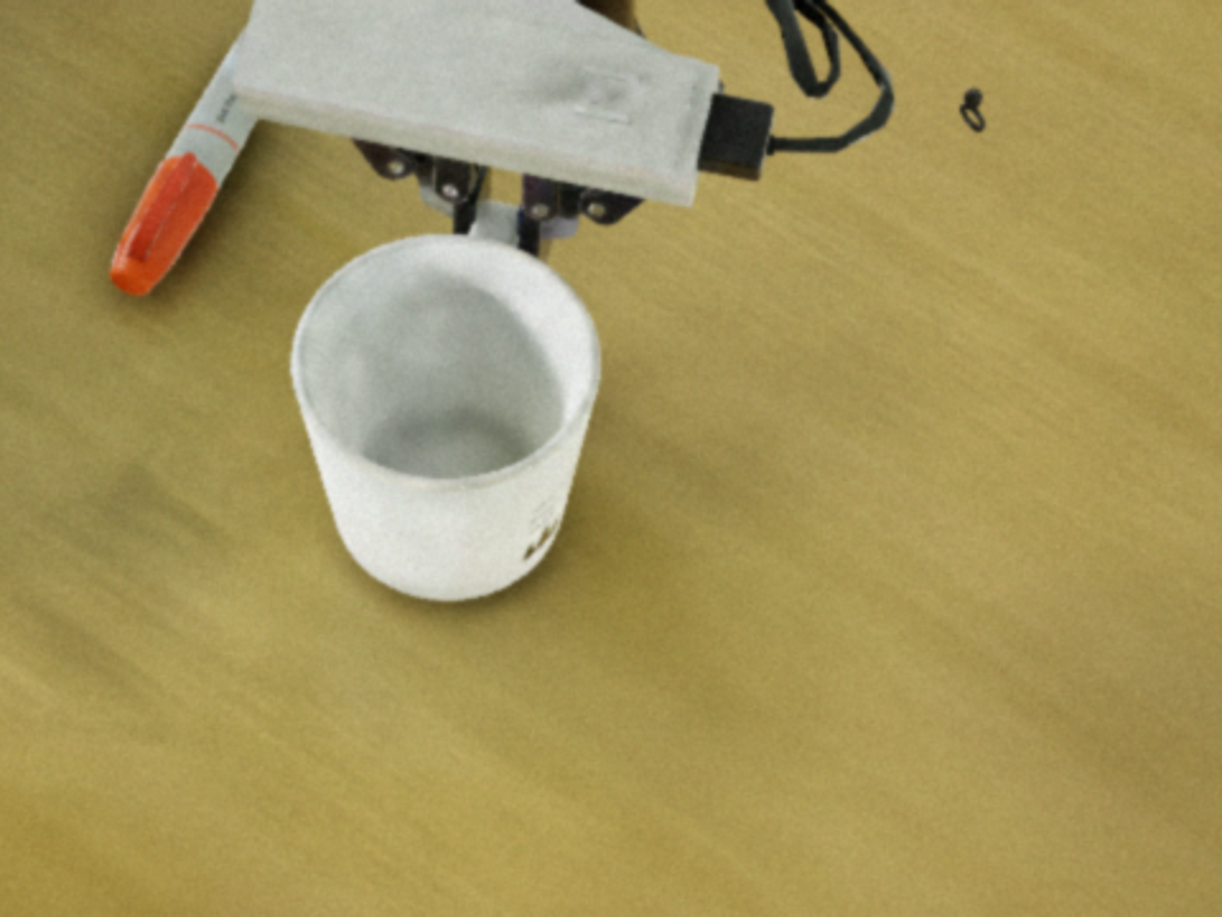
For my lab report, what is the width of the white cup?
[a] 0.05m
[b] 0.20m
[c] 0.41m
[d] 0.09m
[d] 0.09m
